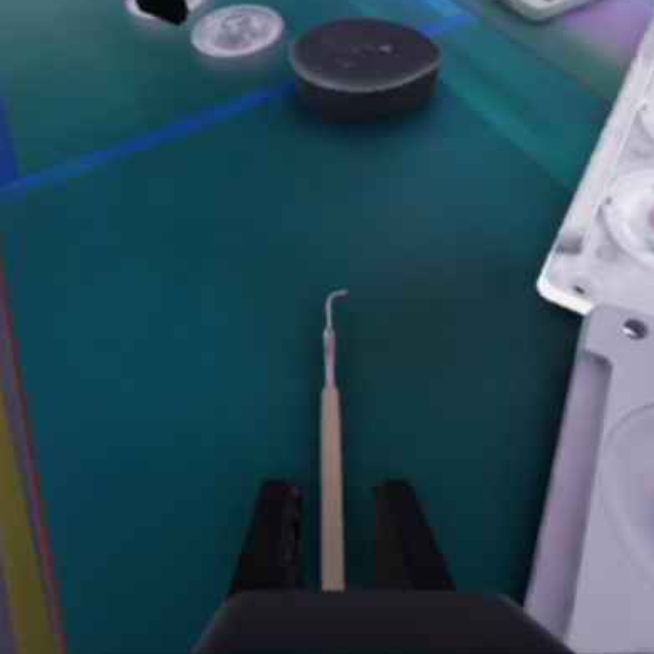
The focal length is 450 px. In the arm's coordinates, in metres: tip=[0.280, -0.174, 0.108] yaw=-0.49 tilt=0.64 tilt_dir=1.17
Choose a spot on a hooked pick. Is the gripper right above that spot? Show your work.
Hooked pick: at (334, 525)
Going straight down, the gripper lands at: (337, 536)
Error right in the image ≈ -0.001 m
Error up in the image ≈ 0.002 m
Image right, in the arm's axes = (cos(yaw), sin(yaw)) = (cos(-0.49), sin(-0.49)) = (0.882, -0.471)
Image up, in the arm's axes = (-sin(yaw), cos(yaw)) = (0.471, 0.882)
Move = error right × image right + error up × image up = -0.001 × (0.882, -0.471) + 0.002 × (0.471, 0.882) = (0.000, 0.002) m
Goal = tip + move = (0.280, -0.174) + (0.000, 0.002) = (0.280, -0.172) m
Distance to move = √(0.000² + 0.002²) = 0.002 m
Lined up (within 0.02 m)? 0.002 < 0.02, so yes
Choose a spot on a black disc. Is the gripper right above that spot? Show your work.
Black disc: at (384, 62)
Going straight down, the gripper lands at: (337, 536)
Error right in the image ≈ 0.026 m
Error up in the image ≈ 0.193 m
Image right, in the arm's axes = (cos(yaw), sin(yaw)) = (cos(-0.49), sin(-0.49)) = (0.882, -0.471)
Image up, in the arm's axes = (-sin(yaw), cos(yaw)) = (0.471, 0.882)
Move = error right × image right + error up × image up = 0.026 × (0.882, -0.471) + 0.193 × (0.471, 0.882) = (0.114, 0.158) m
Goal = tip + move = (0.280, -0.174) + (0.114, 0.158) = (0.394, -0.016) m
Distance to move = √(0.114² + 0.158²) = 0.195 m
Lined up (within 0.02 m)? 0.195 ≥ 0.02, so no
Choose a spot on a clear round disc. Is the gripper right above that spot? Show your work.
Clear round disc: at (208, 34)
Going straight down, the gripper lands at: (337, 536)
Error right in the image ≈ -0.074 m
Error up in the image ≈ 0.266 m
Image right, in the arm's axes = (cos(yaw), sin(yaw)) = (cos(-0.49), sin(-0.49)) = (0.882, -0.471)
Image up, in the arm's axes = (-sin(yaw), cos(yaw)) = (0.471, 0.882)
Move = error right × image right + error up × image up = -0.074 × (0.882, -0.471) + 0.266 × (0.471, 0.882) = (0.060, 0.269) m
Goal = tip + move = (0.280, -0.174) + (0.060, 0.269) = (0.340, 0.095) m
Distance to move = √(0.060² + 0.269²) = 0.276 m
Lined up (within 0.02 m)? 0.276 ≥ 0.02, so no
